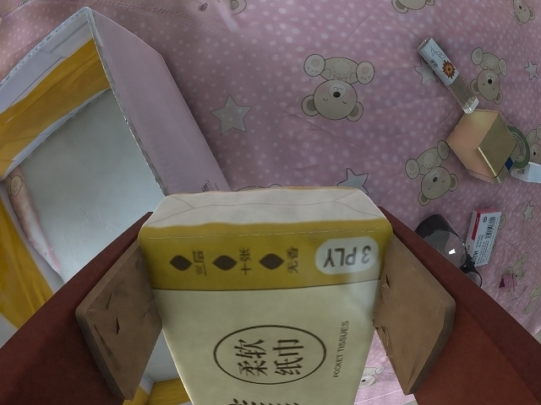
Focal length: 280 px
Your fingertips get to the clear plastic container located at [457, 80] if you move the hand 7 in right, 3 in up and 6 in forward.
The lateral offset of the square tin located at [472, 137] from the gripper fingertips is 7 in right.
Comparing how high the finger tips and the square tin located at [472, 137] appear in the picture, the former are lower.
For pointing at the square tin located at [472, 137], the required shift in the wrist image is up.
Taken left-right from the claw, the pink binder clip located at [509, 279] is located 14 in right.
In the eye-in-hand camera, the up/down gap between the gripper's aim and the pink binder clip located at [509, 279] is 6 in down.
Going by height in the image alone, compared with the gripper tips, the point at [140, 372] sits lower.
